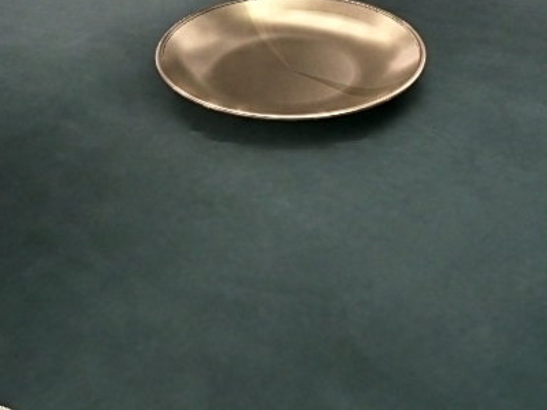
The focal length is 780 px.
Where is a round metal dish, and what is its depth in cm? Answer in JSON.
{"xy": [297, 58], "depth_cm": 41.1}
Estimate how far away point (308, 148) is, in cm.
34.2
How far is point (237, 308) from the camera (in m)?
0.261
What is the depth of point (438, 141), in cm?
34.4
